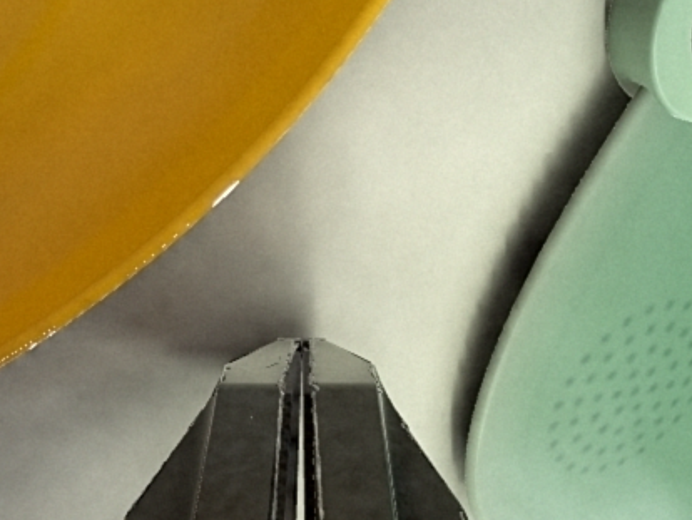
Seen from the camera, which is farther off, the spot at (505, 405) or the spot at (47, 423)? spot at (505, 405)
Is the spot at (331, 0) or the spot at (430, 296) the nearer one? spot at (331, 0)
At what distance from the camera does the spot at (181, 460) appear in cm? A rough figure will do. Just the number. 9
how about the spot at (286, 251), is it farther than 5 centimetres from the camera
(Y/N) Y
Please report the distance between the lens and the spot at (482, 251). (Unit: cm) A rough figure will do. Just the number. 13
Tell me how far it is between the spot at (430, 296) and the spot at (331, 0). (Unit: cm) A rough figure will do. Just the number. 6
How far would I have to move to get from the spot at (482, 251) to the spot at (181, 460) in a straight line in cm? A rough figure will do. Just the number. 6
